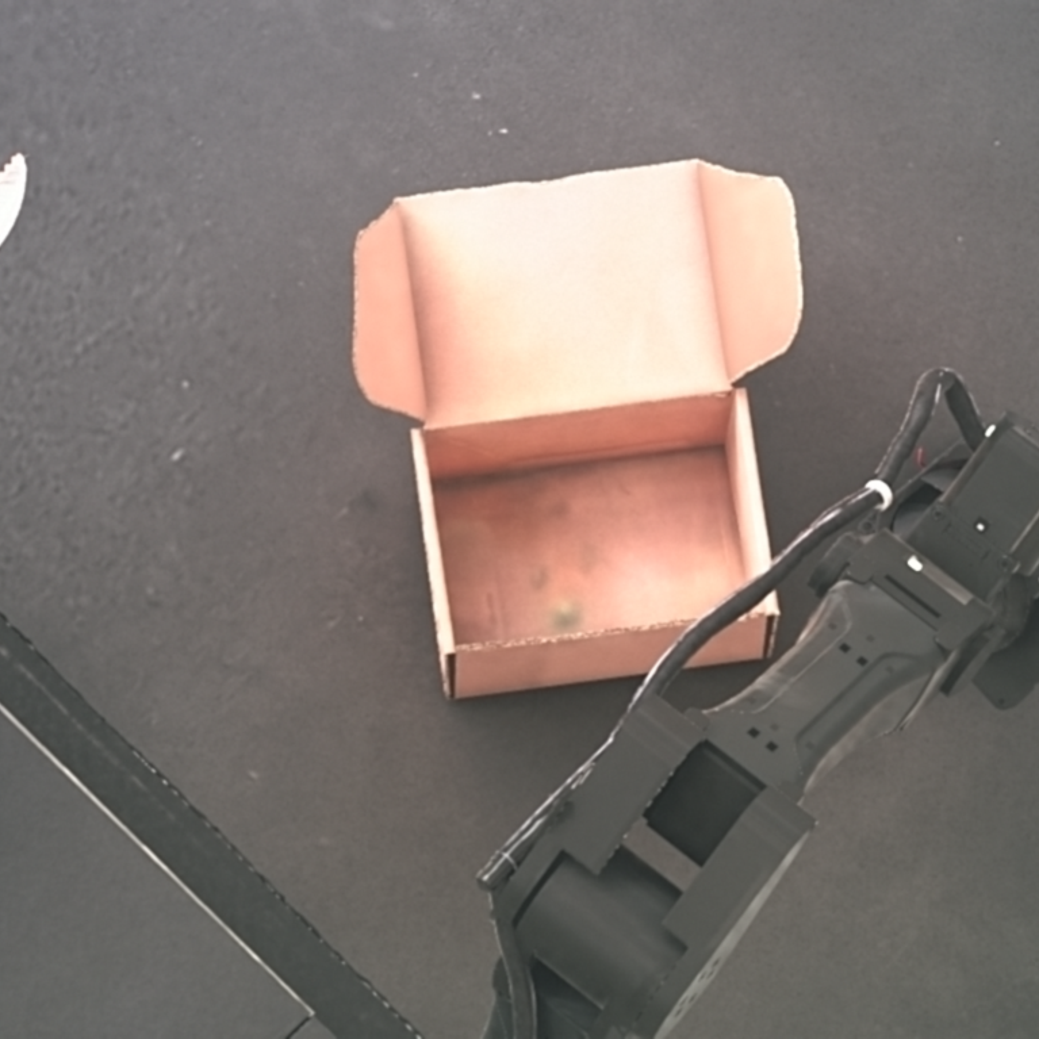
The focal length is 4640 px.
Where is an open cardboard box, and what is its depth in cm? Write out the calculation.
Pixel: (693, 279)
Opposite edges: (560, 180), (623, 676)
Apparent size = sqrt((623 - 560)**2 + (676 - 180)**2) = 500 px
Physical size ~ 26.2 cm
Distance from the camera = focal length * physical size / apparent size = 4640 * 26.2 / 500 = 243.1 cm
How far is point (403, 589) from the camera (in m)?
2.472
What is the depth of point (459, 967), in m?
2.410
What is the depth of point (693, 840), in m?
2.022
